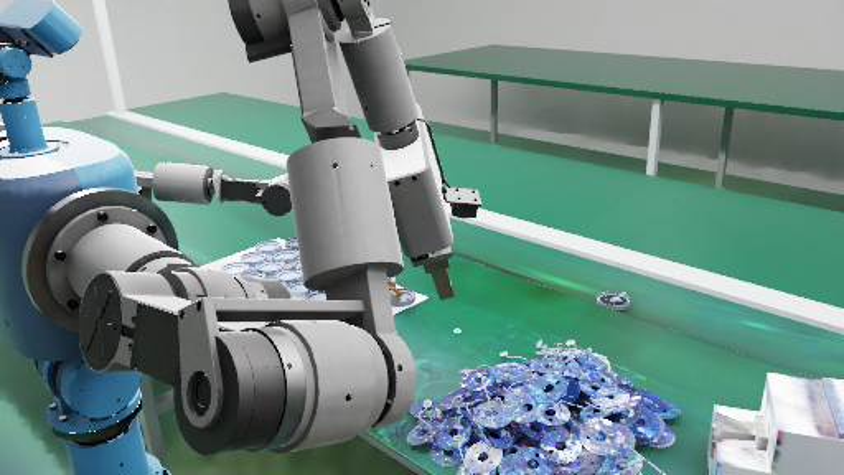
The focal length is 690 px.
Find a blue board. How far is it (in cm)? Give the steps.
Position in the image: (498, 370)
Endpoints: (491, 370), (527, 379)
Size in the image = √((527 - 491)² + (379 - 370)²) = 37 px
Real size ≈ 5.5 cm
Distance = focal length × real size / size in the image = 690 × 5.5 / 37 = 102.6 cm
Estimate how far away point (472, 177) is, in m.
2.196
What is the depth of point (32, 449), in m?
2.195
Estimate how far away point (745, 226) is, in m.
1.735
